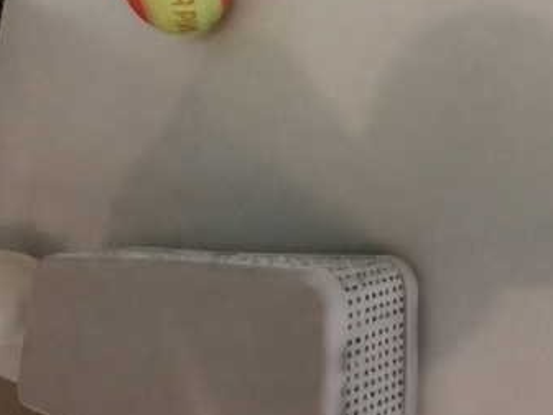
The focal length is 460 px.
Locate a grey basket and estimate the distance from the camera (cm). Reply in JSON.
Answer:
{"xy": [181, 328], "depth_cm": 23.6}

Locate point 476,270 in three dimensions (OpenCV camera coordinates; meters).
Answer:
(0.093, 0.029, 0.199)

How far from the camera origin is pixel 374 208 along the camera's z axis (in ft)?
0.79

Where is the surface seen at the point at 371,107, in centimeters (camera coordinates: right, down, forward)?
(5.4, -5.6, 24.5)

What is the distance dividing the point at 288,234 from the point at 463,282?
0.11 metres

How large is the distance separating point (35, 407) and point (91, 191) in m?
0.17

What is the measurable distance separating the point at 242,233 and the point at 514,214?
17.2 centimetres

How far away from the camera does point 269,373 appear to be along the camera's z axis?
0.20m

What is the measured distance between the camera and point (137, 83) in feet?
1.33

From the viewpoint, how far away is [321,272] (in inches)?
7.42

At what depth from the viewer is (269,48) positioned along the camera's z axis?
0.998ft

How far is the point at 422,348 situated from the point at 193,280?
11.3cm

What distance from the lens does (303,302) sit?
0.614ft

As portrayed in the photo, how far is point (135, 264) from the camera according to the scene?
0.27 m

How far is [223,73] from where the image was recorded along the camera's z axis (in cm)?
33.3
